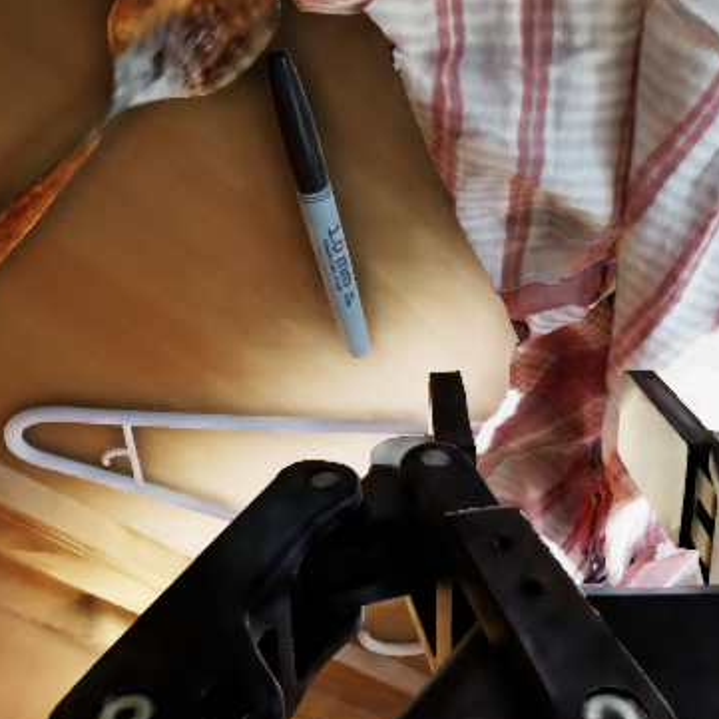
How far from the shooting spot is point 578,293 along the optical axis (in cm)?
29.2

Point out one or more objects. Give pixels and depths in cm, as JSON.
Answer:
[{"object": "white clothes hanger", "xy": [100, 477], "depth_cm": 37.3}, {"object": "metal spoon", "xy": [200, 20], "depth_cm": 21.7}, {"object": "marker", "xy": [351, 319], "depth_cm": 29.3}]

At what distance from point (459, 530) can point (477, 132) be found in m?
0.151

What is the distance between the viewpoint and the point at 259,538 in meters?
0.106

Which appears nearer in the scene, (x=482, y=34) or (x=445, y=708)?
(x=445, y=708)

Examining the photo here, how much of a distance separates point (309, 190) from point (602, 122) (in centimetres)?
9.9

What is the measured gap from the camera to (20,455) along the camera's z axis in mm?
359

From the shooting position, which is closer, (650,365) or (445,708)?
(445,708)

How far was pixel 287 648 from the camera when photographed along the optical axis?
107 millimetres

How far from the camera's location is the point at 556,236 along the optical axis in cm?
27.2

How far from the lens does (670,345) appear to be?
26.1cm

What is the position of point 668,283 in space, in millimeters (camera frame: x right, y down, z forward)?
(106, -26, 246)

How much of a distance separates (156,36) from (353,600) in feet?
0.591

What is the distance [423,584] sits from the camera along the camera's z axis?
126 mm

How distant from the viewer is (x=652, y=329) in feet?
0.846

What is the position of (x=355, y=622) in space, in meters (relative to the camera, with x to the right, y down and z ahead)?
(0.000, 0.042, 0.125)
